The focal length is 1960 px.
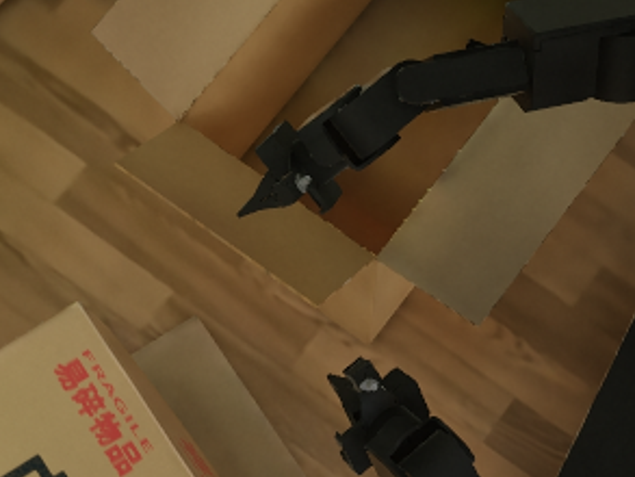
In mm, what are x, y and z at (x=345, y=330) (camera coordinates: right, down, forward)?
(38, 124, 2647)

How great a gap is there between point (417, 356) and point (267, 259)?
0.46 m

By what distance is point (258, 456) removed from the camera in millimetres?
2581

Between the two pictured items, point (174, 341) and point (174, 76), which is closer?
point (174, 76)

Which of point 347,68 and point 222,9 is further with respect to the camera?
point 347,68

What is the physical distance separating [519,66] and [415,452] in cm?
44.0

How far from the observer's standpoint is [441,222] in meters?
2.34

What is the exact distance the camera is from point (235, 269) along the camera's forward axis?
2676mm

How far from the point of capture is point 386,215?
106.13 inches

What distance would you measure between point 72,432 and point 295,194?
1.482 ft

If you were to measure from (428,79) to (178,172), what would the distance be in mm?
376

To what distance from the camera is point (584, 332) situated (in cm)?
264.9

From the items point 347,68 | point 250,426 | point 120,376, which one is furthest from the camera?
point 347,68

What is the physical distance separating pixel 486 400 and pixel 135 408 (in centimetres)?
54.7

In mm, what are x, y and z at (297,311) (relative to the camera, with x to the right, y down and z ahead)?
(-26, 98, 2656)

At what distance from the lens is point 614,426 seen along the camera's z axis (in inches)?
92.66

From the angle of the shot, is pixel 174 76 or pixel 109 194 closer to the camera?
pixel 174 76

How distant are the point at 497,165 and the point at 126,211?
0.59 meters

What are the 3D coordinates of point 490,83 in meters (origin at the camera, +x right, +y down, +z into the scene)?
(0.185, -0.166, 2.091)

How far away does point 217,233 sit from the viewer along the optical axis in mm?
2245

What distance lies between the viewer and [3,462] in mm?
2263

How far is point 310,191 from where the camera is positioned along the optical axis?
2097mm

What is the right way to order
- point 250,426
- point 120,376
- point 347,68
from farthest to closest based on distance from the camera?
point 347,68 > point 250,426 > point 120,376
